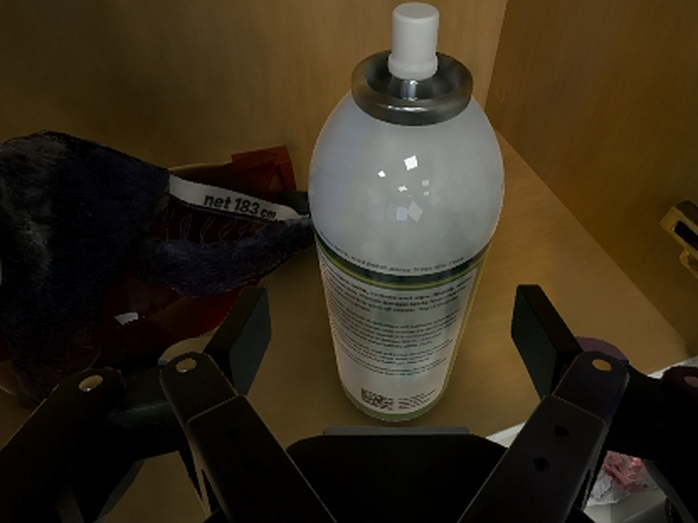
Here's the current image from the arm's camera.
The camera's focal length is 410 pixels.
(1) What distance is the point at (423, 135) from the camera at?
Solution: 0.100 metres
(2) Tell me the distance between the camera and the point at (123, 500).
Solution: 0.217 metres
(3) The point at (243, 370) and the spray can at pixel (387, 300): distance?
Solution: 0.047 metres
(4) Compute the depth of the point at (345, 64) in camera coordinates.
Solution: 0.328 metres
